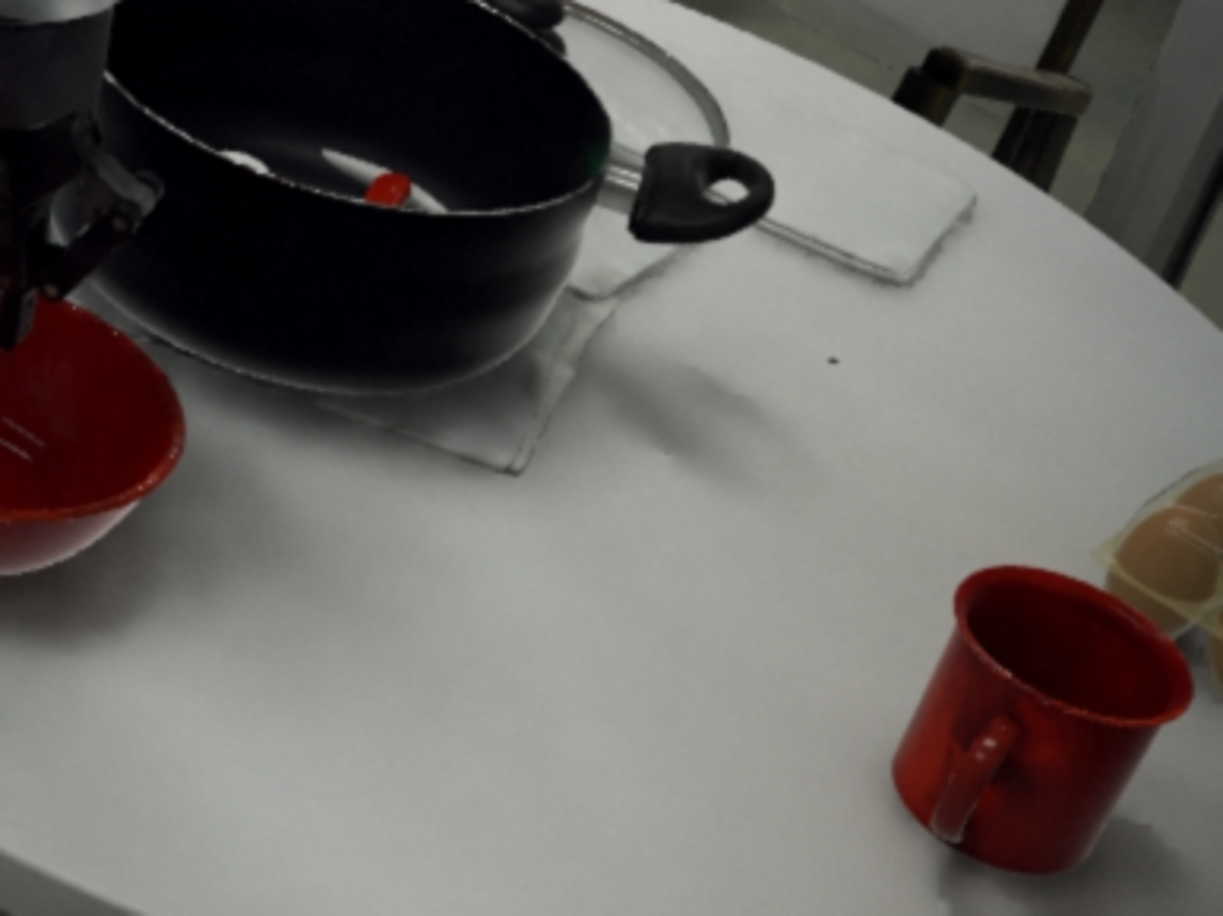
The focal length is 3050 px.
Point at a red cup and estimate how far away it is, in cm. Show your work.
Pixel: (1034, 712)
Opposite edges: (968, 855), (1101, 591)
Size in the image = sqrt((1101 - 968)^2 + (855 - 591)^2) = 296 px
Physical size ≈ 11.4 cm
Depth = focal length * physical size / size in the image = 3050 * 11.4 / 296 = 117.5 cm
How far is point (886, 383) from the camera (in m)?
1.424
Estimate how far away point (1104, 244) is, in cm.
162.0
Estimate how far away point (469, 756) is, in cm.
110.0
